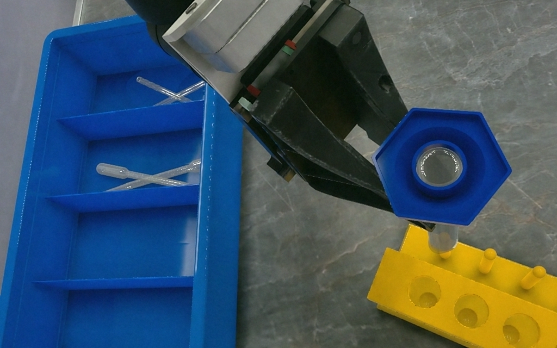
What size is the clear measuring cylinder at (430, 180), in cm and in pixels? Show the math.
True span ≈ 5.8 cm
Opposite edges: (399, 218), (484, 116)
Span in pixels = √((484 - 399)² + (218 - 116)²) = 133 px
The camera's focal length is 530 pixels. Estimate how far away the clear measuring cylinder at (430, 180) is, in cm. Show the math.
Depth = focal length · true span / span in pixels = 530 · 5.8 / 133 = 23.1 cm
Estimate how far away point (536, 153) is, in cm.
46.0
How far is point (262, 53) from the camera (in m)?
0.255
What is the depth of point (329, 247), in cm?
48.7
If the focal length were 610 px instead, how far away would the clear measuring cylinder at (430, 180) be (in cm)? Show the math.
Depth = focal length · true span / span in pixels = 610 · 5.8 / 133 = 26.6 cm
